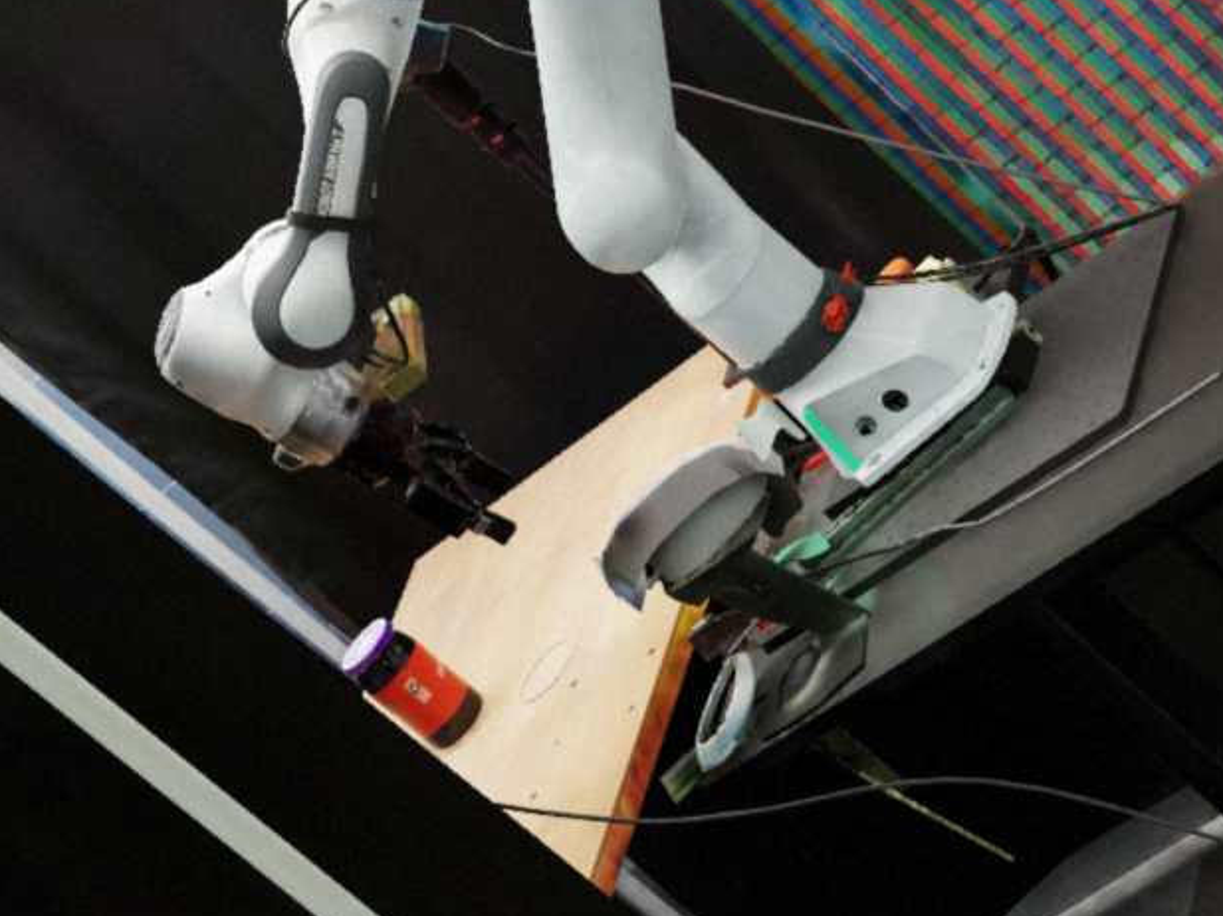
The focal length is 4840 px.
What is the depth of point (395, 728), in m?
3.78
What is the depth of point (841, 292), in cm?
422.9
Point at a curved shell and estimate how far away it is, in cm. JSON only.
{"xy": [653, 544], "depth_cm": 414.6}
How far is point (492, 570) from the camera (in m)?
5.04
